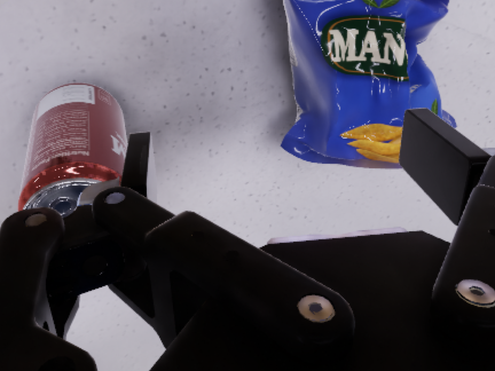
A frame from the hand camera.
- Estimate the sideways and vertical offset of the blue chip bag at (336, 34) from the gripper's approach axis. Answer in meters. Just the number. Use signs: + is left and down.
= [-0.057, -0.010]
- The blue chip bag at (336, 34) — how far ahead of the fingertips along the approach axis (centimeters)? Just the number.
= 10.3
